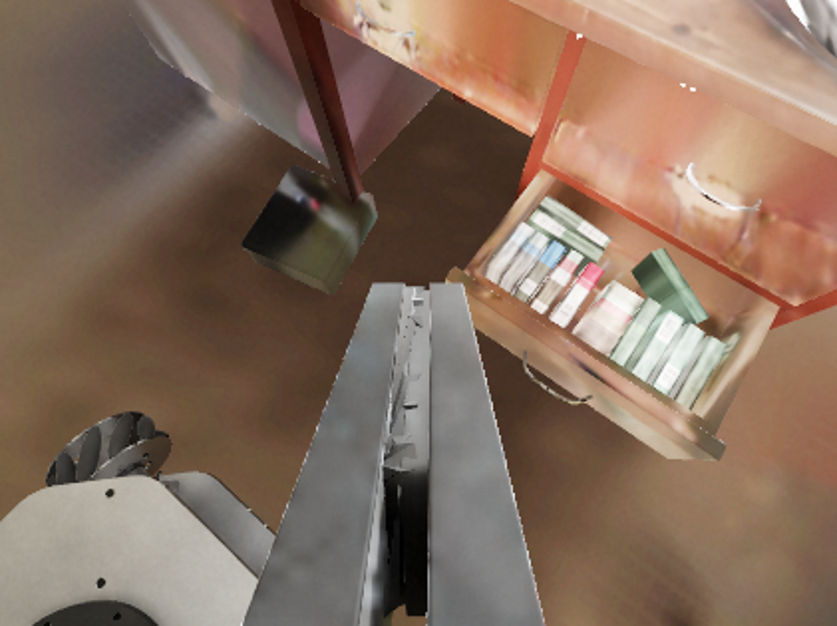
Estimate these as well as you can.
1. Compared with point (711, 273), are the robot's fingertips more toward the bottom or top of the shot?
bottom
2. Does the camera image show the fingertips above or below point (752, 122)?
below
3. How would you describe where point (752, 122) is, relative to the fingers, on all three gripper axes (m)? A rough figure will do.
right by 0.25 m, up by 0.03 m and forward by 0.28 m
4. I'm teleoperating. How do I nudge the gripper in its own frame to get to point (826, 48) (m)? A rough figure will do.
right by 0.27 m, up by 0.08 m and forward by 0.26 m
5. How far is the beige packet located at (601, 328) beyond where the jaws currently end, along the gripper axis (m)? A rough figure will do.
approx. 0.34 m
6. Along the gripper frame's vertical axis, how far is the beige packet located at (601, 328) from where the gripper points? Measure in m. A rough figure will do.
down by 0.19 m
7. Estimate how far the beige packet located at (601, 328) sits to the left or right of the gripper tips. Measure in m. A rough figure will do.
right by 0.19 m
